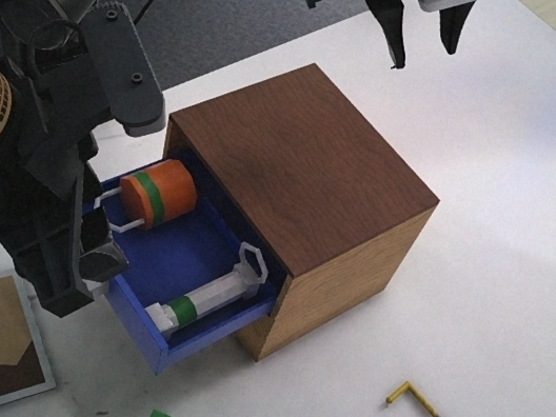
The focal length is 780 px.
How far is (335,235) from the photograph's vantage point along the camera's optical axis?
1.899 ft

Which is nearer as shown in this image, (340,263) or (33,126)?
(33,126)

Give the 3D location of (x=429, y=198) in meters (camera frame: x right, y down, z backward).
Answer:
(0.120, -0.008, -0.622)

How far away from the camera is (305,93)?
2.176 ft

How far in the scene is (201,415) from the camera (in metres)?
0.620

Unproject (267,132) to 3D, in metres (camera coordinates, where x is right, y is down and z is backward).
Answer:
(-0.008, -0.061, -0.627)

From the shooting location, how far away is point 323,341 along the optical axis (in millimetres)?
685

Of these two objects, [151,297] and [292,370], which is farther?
[292,370]

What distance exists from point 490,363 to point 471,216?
0.169 metres

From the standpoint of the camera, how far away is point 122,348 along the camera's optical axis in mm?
640

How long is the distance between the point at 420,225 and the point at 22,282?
1.096 feet

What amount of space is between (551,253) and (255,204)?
37.9cm

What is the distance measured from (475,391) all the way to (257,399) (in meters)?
0.198

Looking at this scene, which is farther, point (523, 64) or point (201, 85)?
point (523, 64)

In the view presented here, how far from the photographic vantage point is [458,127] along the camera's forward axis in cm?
89.1

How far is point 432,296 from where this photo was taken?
2.430 feet

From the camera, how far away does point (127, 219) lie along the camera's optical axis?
622 millimetres
